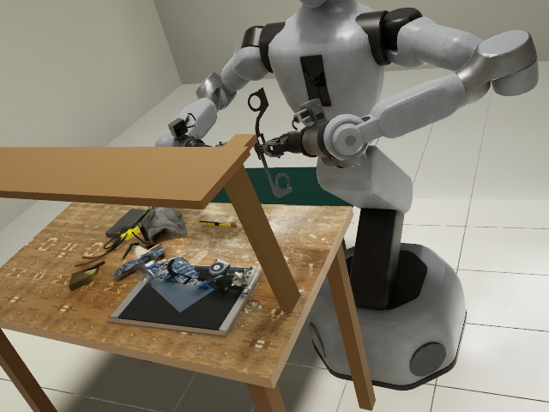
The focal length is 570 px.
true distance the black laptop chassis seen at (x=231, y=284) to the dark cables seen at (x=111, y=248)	0.48 m.
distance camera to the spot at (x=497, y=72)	1.10 m.
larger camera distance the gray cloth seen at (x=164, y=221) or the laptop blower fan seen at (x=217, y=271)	The gray cloth.
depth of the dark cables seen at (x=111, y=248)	1.71 m.
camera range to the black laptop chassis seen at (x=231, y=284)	1.43 m.
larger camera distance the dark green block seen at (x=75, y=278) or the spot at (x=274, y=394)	The dark green block seen at (x=75, y=278).
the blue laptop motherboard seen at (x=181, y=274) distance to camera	1.50 m.
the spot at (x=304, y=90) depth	1.50 m.
